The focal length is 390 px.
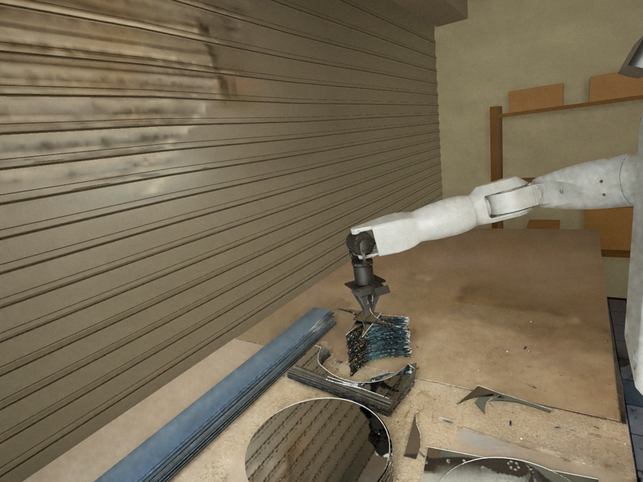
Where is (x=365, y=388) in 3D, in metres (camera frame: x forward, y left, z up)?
(1.051, -0.119, -0.401)

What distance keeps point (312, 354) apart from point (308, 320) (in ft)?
0.722

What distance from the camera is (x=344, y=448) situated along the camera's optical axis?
82.0 centimetres

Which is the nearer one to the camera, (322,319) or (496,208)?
(496,208)

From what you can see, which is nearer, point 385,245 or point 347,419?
point 347,419

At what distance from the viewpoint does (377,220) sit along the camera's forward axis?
1.100 meters

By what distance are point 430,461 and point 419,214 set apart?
23.35 inches

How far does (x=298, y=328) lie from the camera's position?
1.407 metres

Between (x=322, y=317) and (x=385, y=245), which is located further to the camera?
(x=322, y=317)

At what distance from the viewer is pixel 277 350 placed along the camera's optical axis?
4.166ft

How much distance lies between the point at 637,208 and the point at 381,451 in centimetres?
65.1

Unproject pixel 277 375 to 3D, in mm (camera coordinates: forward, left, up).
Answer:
(1215, 138, -421)

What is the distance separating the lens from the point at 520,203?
1.020 meters

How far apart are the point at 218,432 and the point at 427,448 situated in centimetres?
52.2

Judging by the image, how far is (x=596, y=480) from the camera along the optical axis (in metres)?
0.748

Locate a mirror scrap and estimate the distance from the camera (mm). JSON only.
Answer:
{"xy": [414, 431], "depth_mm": 928}

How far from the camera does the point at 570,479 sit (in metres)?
0.756

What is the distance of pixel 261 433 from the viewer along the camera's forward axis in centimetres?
89.3
